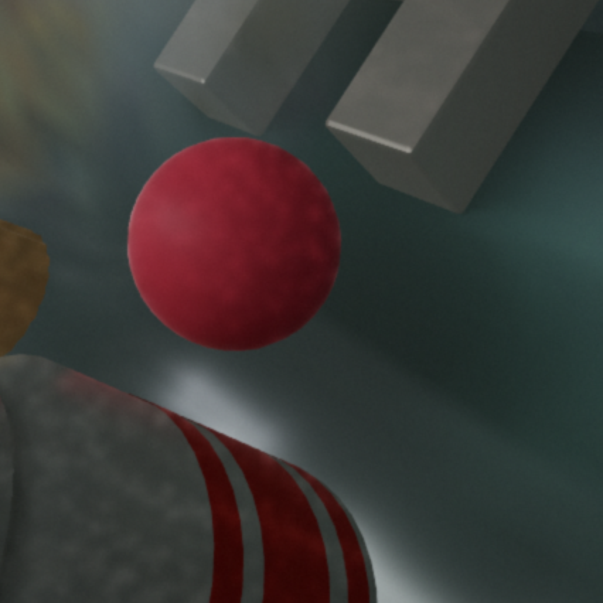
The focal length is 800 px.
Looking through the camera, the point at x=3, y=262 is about twenty-eight centimetres away.
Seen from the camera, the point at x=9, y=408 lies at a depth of twelve centimetres.
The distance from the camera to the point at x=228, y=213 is eighteen centimetres.
